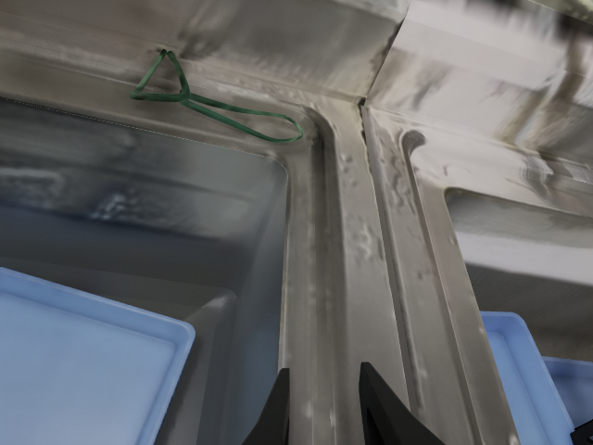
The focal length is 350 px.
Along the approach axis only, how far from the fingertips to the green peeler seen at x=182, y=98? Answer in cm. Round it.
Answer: 21
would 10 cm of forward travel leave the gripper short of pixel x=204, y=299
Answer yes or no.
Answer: yes
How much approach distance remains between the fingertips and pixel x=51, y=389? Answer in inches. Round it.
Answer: 6
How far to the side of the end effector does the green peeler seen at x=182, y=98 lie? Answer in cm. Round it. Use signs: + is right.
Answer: -11
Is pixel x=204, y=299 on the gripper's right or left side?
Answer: left
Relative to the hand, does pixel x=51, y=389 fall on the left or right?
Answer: left
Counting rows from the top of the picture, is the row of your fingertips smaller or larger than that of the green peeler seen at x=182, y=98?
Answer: larger
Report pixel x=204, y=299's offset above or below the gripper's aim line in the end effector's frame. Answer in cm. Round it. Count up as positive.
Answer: -19
